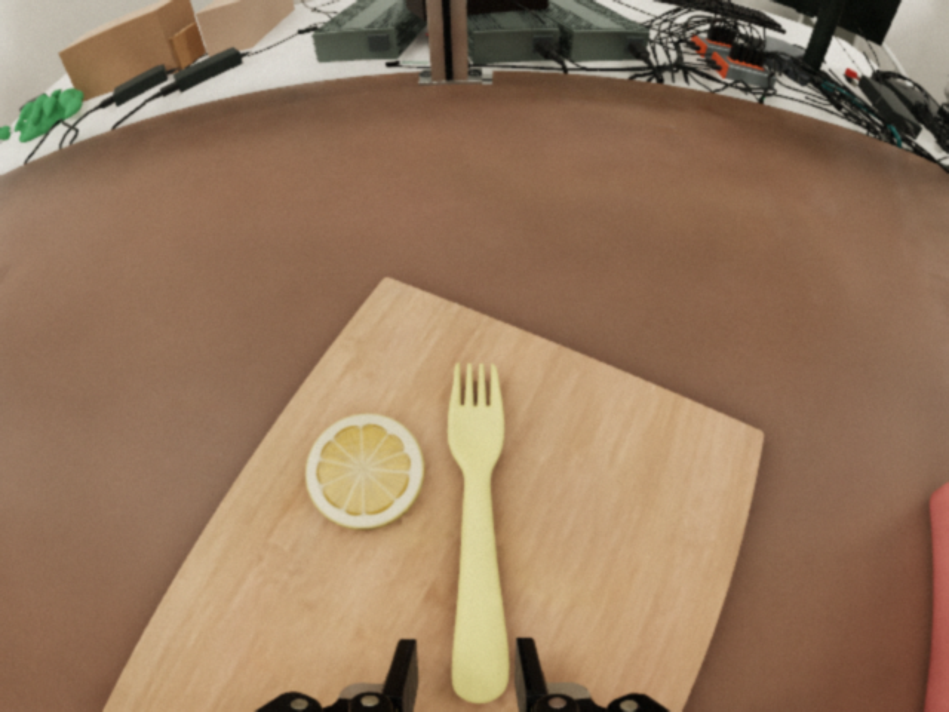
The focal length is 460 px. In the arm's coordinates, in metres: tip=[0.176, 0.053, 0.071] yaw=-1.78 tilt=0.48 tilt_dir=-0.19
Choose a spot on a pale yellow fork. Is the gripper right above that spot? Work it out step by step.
Pale yellow fork: at (478, 559)
Spot straight below the gripper: (467, 655)
Offset right in the image ≈ 0.004 m
Offset up in the image ≈ 0.042 m
Image right, in the arm's axes = (cos(yaw), sin(yaw)) = (cos(-1.78), sin(-1.78)) = (-0.208, -0.978)
Image up, in the arm's axes = (-sin(yaw), cos(yaw)) = (0.978, -0.208)
Move = offset right * image right + offset up * image up = 0.004 * (-0.208, -0.978) + 0.042 * (0.978, -0.208) = (0.040, -0.013) m
Goal = tip + move = (0.176, 0.053) + (0.040, -0.013) = (0.216, 0.040) m
Distance to move = sqrt(0.040^2 + (-0.013)^2) = 0.042 m
Lined up (within 0.02 m)? 0.042 >= 0.02, so no
